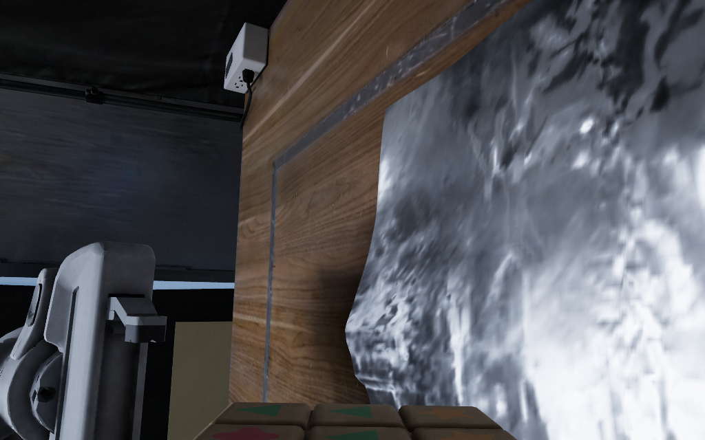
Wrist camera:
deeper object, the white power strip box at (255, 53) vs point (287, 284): the white power strip box at (255, 53)
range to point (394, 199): 405 mm
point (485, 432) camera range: 84 mm
